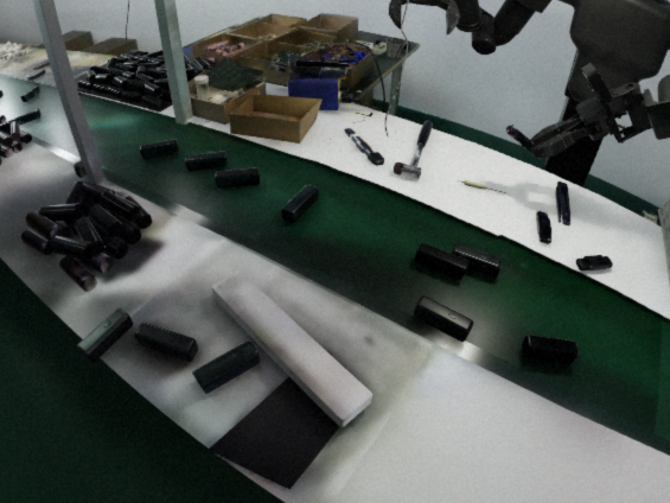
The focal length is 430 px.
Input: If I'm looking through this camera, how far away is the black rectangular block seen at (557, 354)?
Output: 61.2 centimeters
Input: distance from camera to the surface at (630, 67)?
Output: 83.0 centimeters
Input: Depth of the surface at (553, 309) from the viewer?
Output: 71.4 centimeters
